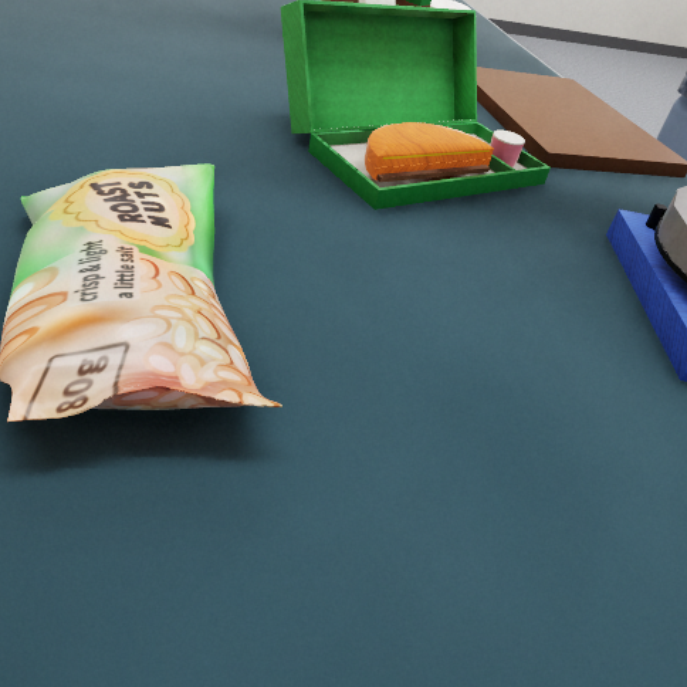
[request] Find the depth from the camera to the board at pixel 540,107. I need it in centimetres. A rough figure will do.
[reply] Around 64 centimeters.
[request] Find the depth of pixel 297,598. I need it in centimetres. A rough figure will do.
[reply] Around 22 centimeters.
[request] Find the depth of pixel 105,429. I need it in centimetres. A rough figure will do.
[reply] Around 26 centimeters.
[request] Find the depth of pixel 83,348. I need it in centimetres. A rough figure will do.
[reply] Around 24 centimeters.
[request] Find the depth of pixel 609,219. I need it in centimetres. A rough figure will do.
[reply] Around 49 centimeters.
